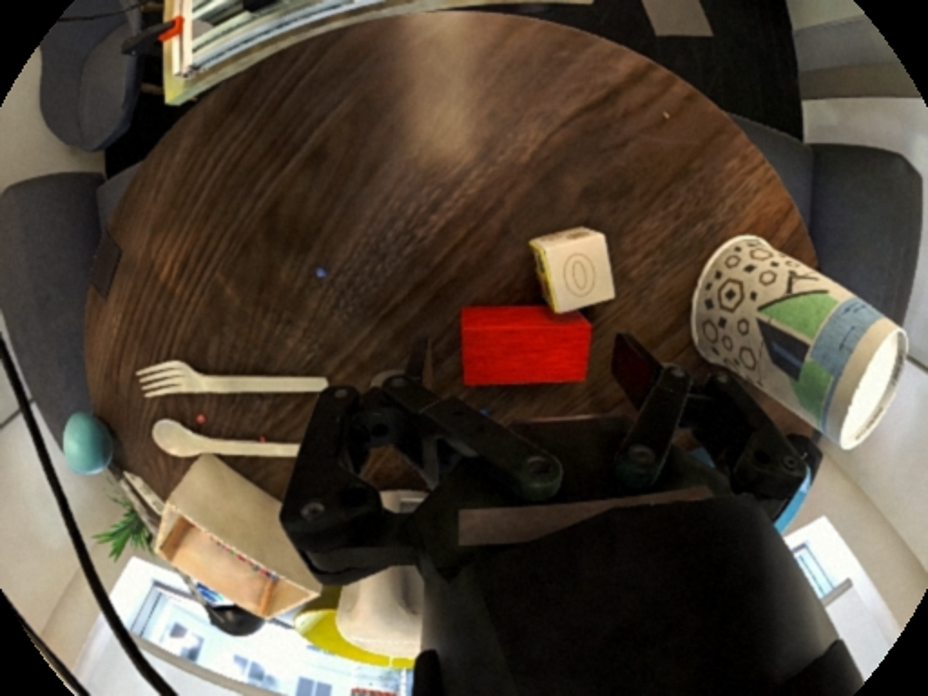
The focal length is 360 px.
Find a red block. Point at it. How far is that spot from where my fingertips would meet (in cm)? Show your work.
Where the fingertips would meet: pixel (521, 340), depth: about 17.3 cm
Red block: pixel (531, 338), depth: about 16.0 cm
Ahead = object depth - fingertip depth = 16.0 - 17.3 = -1.3 cm
Right of the fingertips: about 0.3 cm
Down from the fingertips: about -0.1 cm
Total distance = sqrt(ahead^2 + right^2 + down^2) = sqrt((-1.3)^2 + 0.3^2 + (-0.1)^2) = 1.3 cm
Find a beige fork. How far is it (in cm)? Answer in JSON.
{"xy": [252, 385], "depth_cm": 19.4}
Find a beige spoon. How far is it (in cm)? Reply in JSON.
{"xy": [164, 430], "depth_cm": 21.4}
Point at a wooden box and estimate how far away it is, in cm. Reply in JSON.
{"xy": [227, 510], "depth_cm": 20.6}
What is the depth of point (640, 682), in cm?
2.2
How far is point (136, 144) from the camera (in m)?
0.891
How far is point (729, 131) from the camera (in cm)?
13.9
